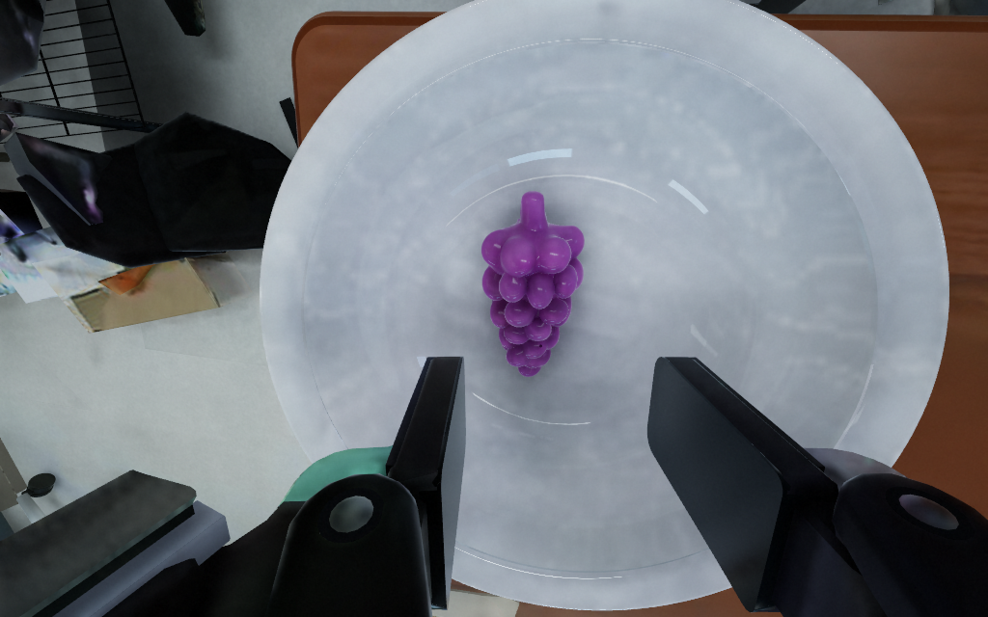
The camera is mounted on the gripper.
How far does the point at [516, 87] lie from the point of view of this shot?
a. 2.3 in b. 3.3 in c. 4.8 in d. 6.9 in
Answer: c
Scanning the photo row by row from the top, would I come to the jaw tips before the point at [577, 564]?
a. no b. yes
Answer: b
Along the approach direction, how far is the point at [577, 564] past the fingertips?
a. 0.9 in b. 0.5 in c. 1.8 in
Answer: c
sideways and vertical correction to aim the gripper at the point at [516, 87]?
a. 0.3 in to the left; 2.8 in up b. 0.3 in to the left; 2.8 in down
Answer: a
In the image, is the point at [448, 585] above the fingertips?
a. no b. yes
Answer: a
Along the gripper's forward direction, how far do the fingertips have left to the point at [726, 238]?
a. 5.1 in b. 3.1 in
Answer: b
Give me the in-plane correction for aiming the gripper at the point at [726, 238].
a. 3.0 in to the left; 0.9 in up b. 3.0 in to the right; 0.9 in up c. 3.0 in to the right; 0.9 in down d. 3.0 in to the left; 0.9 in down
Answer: b
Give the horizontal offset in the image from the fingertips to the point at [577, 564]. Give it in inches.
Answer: 0.8 in to the right
